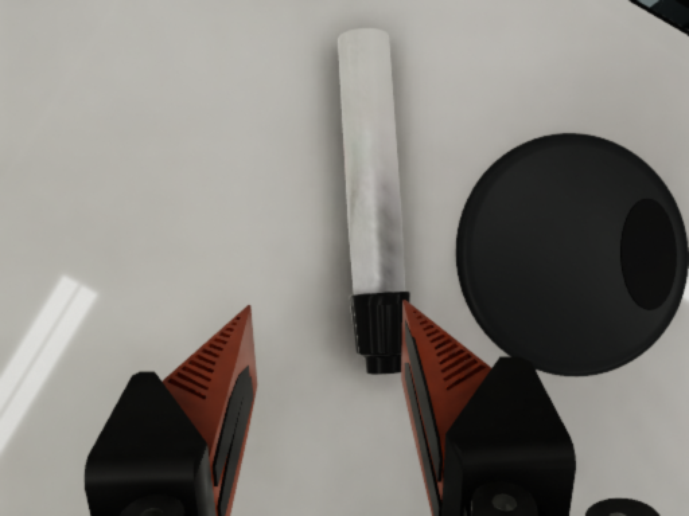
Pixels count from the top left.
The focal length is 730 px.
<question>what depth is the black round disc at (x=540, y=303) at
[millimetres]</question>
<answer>266 millimetres</answer>
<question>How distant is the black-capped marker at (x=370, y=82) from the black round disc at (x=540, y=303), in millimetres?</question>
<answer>100 millimetres</answer>
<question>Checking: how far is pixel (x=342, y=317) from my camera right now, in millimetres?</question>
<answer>260 millimetres</answer>
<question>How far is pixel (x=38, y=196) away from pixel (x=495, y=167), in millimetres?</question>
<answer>162 millimetres</answer>
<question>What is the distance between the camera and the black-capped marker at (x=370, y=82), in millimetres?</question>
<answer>246 millimetres</answer>
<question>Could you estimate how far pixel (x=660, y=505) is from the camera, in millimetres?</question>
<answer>271 millimetres</answer>
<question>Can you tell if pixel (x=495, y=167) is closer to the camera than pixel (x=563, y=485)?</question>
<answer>nope</answer>
